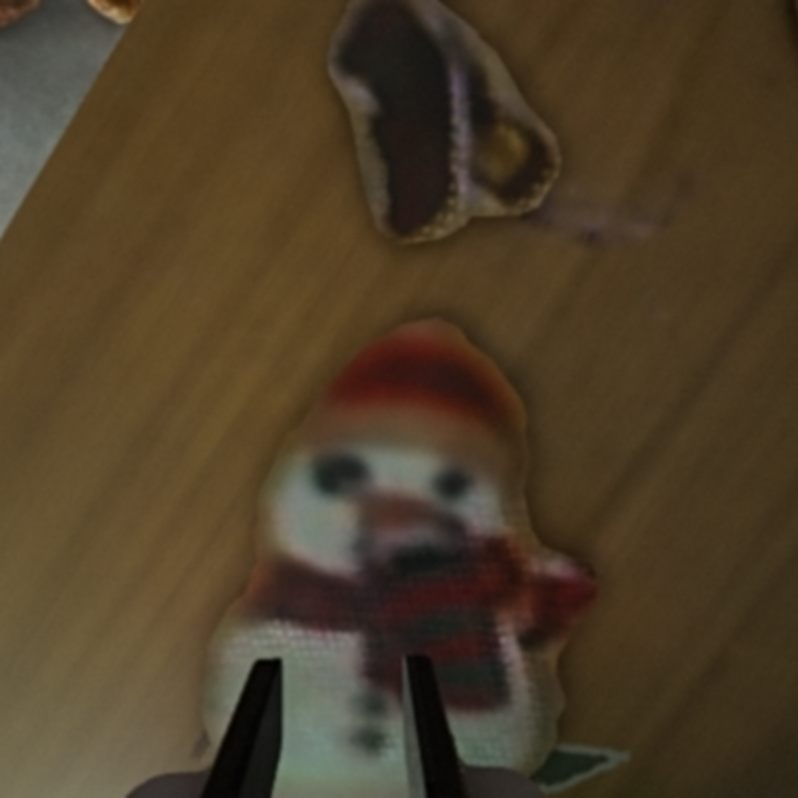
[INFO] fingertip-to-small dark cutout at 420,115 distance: 14.8 centimetres.
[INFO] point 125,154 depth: 12.4 centimetres.
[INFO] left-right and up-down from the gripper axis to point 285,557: Left: 1.7 centimetres and up: 2.2 centimetres.
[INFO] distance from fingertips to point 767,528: 12.8 centimetres.
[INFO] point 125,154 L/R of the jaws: Left.
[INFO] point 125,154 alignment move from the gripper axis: Left: 6.2 centimetres and up: 13.6 centimetres.
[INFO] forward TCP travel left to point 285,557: 2.5 centimetres.
